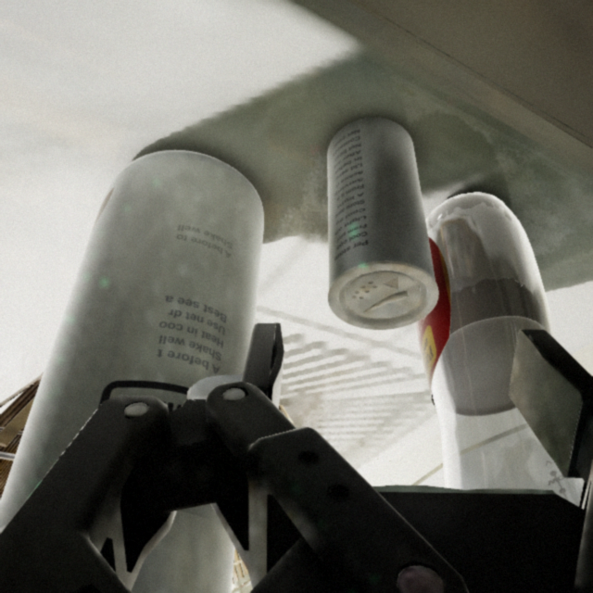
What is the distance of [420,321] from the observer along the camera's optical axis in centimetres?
28.1

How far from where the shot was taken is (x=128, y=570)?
10.3 centimetres

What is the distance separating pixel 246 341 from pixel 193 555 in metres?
0.09

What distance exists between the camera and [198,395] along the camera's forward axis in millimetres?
128

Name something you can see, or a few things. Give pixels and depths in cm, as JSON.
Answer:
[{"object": "shaker can", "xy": [369, 164], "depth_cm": 24.0}]

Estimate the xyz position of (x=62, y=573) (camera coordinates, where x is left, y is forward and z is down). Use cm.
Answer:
(3.0, 7.4, 3.5)

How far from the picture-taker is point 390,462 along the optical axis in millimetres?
551

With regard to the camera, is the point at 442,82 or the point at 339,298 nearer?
the point at 339,298

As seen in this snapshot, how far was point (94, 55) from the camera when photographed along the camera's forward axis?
0.790 ft

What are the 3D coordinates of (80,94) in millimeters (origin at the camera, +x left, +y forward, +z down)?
(95, 255, -89)

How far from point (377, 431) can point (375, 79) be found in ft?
1.09

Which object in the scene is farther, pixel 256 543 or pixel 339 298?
pixel 339 298

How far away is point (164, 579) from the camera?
0.17 m

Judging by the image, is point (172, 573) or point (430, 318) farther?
point (430, 318)

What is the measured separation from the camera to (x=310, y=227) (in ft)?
1.03

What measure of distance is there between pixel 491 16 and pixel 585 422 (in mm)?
295

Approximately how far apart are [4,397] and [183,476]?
42.1cm

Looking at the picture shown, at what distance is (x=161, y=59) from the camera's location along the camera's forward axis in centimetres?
24.2
